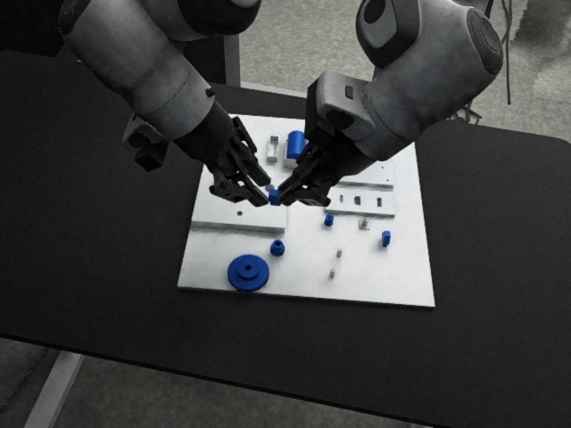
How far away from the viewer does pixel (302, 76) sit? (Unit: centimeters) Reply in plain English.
It's about 236.2 cm away.
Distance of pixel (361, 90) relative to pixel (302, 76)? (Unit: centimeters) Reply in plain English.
approx 183.8 cm
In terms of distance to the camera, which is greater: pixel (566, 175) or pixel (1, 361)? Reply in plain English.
Pixel (1, 361) is more distant.
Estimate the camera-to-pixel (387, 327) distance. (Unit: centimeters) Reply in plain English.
Approximately 73.4 cm.
